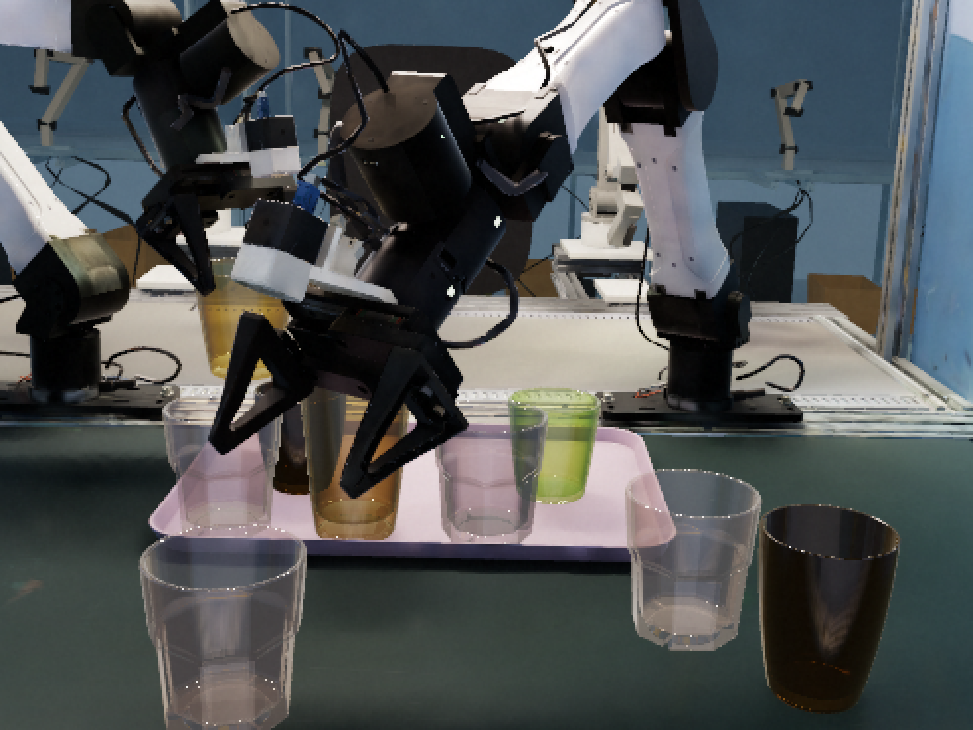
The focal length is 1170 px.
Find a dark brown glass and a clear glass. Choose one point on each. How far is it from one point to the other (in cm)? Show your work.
Dark brown glass: at (823, 667), depth ~ 63.7 cm
Clear glass: at (202, 578), depth ~ 64.6 cm
Gap in the image plane ~ 34.3 cm
Depth gap = 64.6 - 63.7 = 0.9 cm
Total distance = sqrt(gap in the image plane**2 + depth gap**2) = sqrt(34.3**2 + 0.9**2) = 34.3 cm
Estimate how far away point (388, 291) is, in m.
0.65
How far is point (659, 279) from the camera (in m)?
1.09
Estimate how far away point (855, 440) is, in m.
1.13
